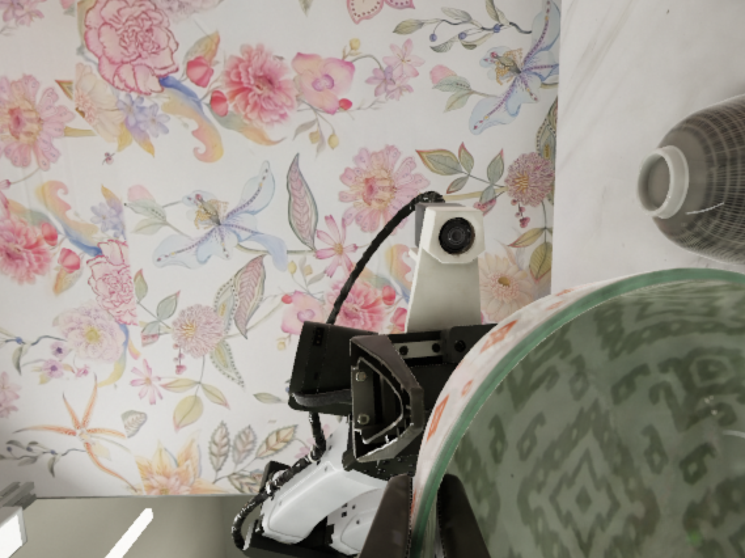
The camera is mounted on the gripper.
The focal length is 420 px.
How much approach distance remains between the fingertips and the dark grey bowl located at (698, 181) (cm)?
The dark grey bowl located at (698, 181) is 19.9 centimetres ahead.
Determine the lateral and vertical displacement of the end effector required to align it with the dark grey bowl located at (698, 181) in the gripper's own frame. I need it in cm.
Slide 16.5 centimetres right and 2.3 centimetres up.
